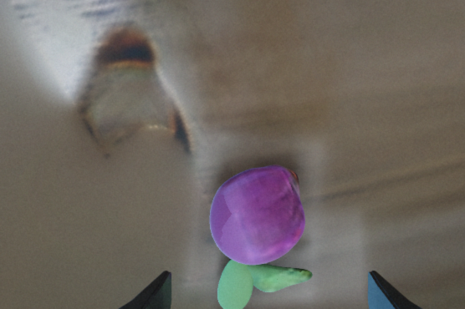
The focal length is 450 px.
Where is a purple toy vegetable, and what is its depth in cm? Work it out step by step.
Pixel: (266, 217)
Endpoints: (215, 242), (303, 230)
Size in the image = sqrt((303 - 215)**2 + (242 - 230)**2) = 89 px
True size ~ 4.6 cm
Distance from the camera = focal length * true size / size in the image = 450 * 4.6 / 89 = 23.3 cm
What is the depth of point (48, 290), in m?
0.289
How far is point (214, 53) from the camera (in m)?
0.227
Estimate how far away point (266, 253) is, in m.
0.222
